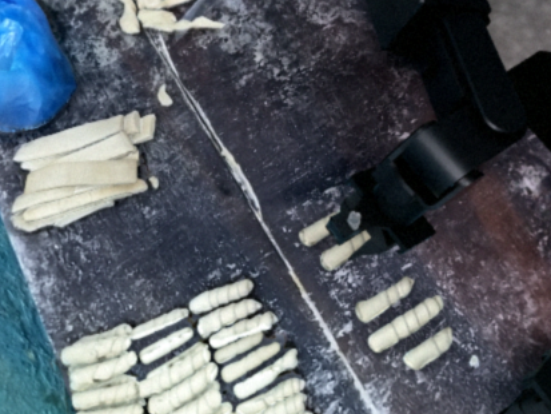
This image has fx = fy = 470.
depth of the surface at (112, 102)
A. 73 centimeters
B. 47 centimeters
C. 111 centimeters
A
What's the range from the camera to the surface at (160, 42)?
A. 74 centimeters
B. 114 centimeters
A
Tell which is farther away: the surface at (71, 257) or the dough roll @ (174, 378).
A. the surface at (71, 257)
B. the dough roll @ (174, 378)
A
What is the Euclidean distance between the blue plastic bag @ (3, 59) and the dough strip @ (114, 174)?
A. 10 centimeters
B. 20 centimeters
B
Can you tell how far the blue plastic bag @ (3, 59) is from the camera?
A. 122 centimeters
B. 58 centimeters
B
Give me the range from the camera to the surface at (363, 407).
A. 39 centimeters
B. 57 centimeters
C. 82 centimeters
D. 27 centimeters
B
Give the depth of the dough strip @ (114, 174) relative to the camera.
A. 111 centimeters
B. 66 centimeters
B
